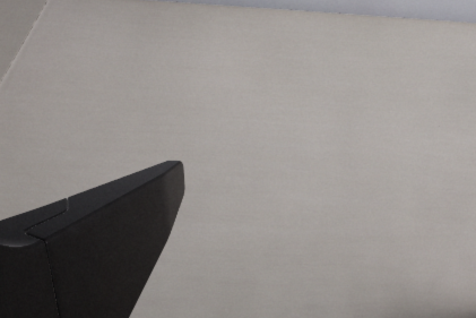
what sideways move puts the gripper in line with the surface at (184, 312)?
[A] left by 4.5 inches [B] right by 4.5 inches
A
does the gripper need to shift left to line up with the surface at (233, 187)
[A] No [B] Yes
B
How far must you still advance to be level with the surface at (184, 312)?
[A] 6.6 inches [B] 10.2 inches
A
